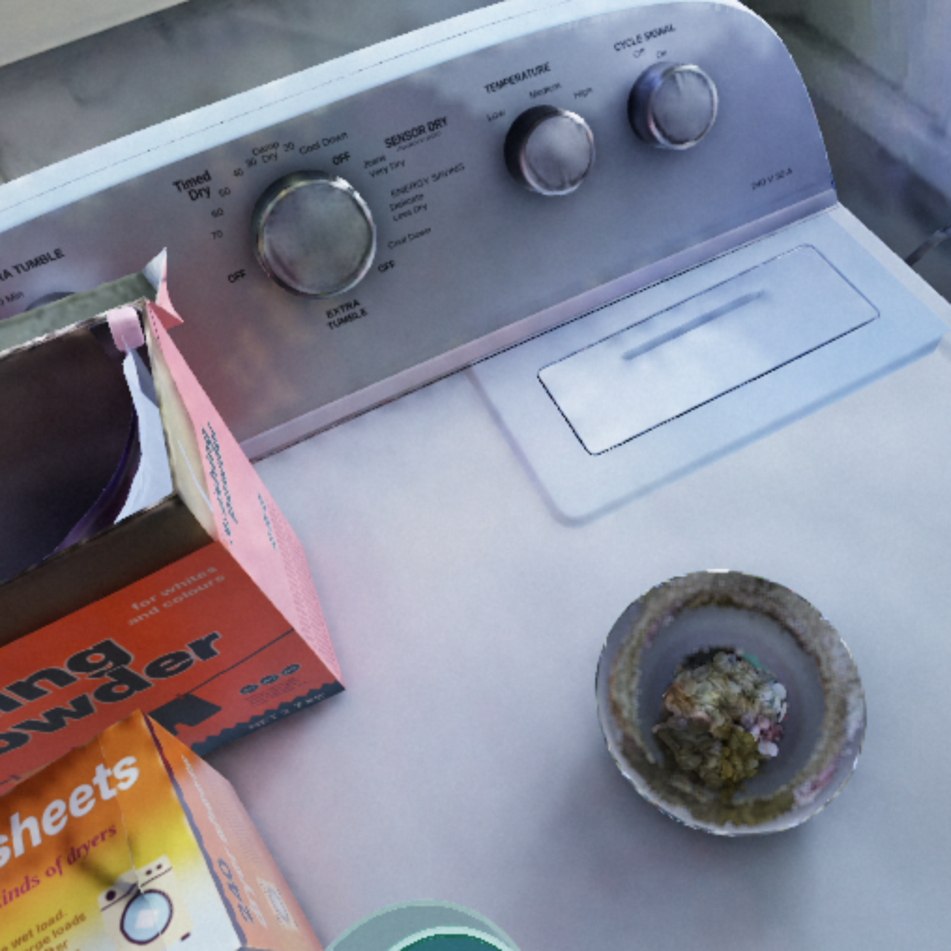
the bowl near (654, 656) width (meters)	0.123
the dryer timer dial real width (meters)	0.069
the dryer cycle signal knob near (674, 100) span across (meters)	0.056
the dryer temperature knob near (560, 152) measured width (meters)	0.056
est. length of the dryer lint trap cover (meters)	0.220
